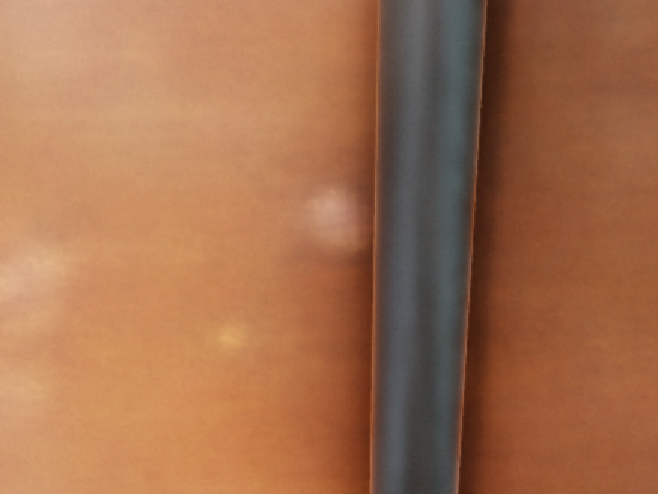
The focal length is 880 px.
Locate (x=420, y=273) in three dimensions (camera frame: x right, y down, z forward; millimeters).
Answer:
(9, 3, 85)

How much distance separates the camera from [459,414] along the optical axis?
0.093 m

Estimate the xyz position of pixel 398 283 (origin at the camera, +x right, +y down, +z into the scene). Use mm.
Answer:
(7, 4, 86)

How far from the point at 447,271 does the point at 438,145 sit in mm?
13

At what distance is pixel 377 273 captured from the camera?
89mm

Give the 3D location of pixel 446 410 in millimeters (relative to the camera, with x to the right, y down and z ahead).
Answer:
(13, 17, 90)

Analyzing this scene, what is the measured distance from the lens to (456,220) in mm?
84

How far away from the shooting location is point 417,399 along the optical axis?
3.50 inches

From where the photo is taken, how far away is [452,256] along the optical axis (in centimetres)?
8.5

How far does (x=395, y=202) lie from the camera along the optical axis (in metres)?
0.084

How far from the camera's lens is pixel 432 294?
0.086 m

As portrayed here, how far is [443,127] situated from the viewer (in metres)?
0.081

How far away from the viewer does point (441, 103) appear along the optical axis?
8.0 cm
